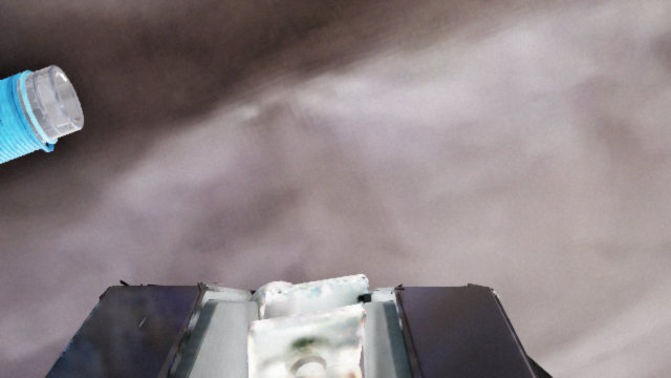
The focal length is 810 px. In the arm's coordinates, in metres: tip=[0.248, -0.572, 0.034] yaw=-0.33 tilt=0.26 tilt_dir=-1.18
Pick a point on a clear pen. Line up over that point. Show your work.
Clear pen: at (27, 110)
Where the gripper would land: (285, 206)
Offset right in the image ≈ -0.029 m
Offset up in the image ≈ 0.021 m
Image right, in the arm's axes = (cos(yaw), sin(yaw)) = (cos(-0.33), sin(-0.33)) = (0.946, -0.324)
Image up, in the arm's axes = (-sin(yaw), cos(yaw)) = (0.324, 0.946)
Move = offset right * image right + offset up * image up = -0.029 * (0.946, -0.324) + 0.021 * (0.324, 0.946) = (-0.021, 0.029) m
Goal = tip + move = (0.248, -0.572) + (-0.021, 0.029) = (0.227, -0.543) m
Length of the move = sqrt((-0.021)^2 + 0.029^2) = 0.036 m
Already lined up (within 0.02 m)? 0.036 >= 0.02, so no
